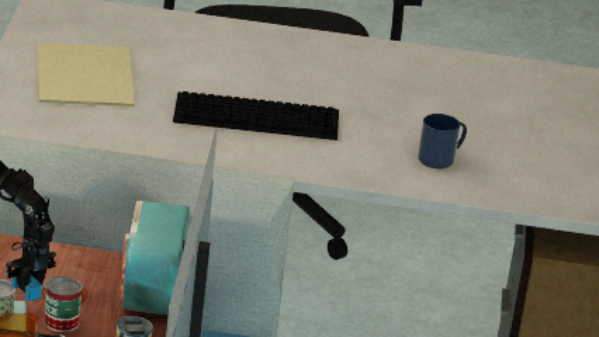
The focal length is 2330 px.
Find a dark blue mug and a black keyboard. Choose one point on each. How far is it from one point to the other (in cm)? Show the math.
Dark blue mug: at (432, 148), depth ≈ 496.8 cm
Black keyboard: at (318, 127), depth ≈ 507.5 cm
Offset across the image ≈ 24.1 cm
Depth offset = 507.5 - 496.8 = 10.7 cm
Total distance = sqrt(offset across the image^2 + depth offset^2) = sqrt(24.1^2 + 10.7^2) = 26.4 cm
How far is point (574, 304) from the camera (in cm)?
499.2
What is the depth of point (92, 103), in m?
5.124
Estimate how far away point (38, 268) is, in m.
4.241
